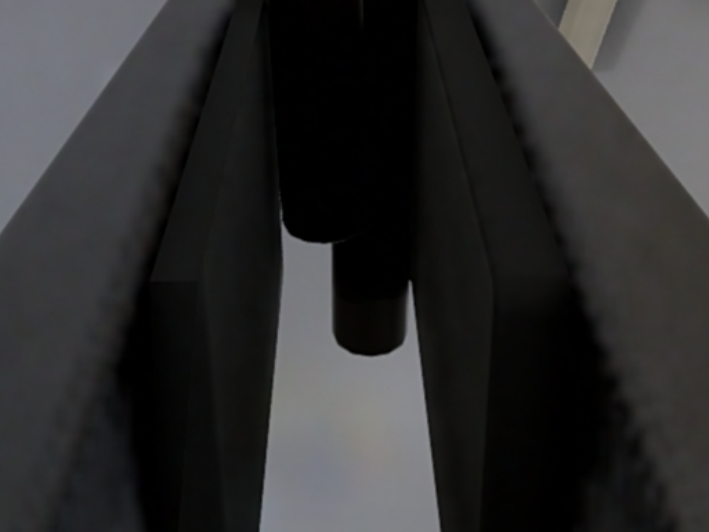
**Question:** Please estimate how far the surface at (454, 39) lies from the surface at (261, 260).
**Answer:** About 0.8 inches

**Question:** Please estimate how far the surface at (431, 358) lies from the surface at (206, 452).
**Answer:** About 1.2 inches

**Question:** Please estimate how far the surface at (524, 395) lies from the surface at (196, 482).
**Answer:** About 0.6 inches

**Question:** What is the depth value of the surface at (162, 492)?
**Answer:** About 1.7 inches

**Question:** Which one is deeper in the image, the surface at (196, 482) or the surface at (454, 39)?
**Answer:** The surface at (454, 39)

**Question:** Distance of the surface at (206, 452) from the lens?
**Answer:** About 1.8 inches

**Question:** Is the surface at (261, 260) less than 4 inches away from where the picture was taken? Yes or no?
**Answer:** Yes

